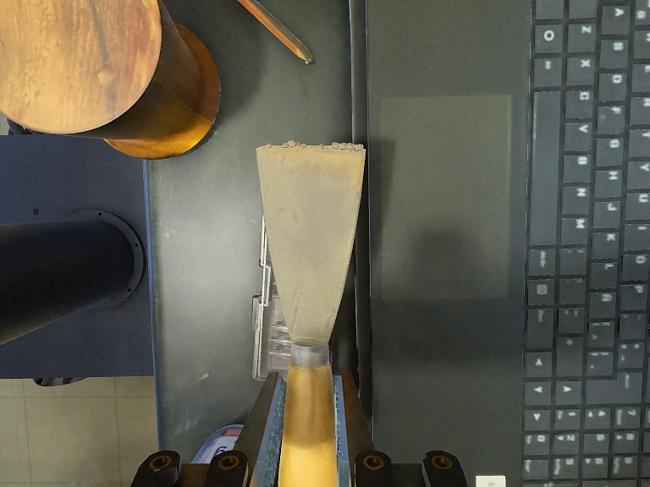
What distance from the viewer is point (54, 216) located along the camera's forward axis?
0.745 meters

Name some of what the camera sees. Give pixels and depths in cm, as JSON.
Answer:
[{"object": "scraper", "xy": [301, 260], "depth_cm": 17.3}, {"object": "orange pencil", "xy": [253, 8], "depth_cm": 24.9}]

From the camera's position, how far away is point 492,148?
230mm

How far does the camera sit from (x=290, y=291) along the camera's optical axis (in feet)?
0.571

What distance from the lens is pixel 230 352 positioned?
0.918 ft

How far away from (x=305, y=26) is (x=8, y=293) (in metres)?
0.447

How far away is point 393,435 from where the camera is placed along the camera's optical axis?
24.9cm

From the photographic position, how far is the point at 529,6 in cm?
22.2

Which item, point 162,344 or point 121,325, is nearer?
point 162,344

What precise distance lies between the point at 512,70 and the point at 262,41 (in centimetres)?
15.7

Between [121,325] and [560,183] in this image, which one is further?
[121,325]

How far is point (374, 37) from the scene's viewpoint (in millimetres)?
224

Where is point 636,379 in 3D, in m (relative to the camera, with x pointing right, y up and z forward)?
(0.196, -0.085, 0.244)

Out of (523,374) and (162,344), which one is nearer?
(523,374)

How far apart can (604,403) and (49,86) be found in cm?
34.9

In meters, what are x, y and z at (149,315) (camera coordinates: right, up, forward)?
(-0.346, -0.142, 0.765)

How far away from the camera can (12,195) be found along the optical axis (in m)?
0.741

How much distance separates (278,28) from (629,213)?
0.805 ft
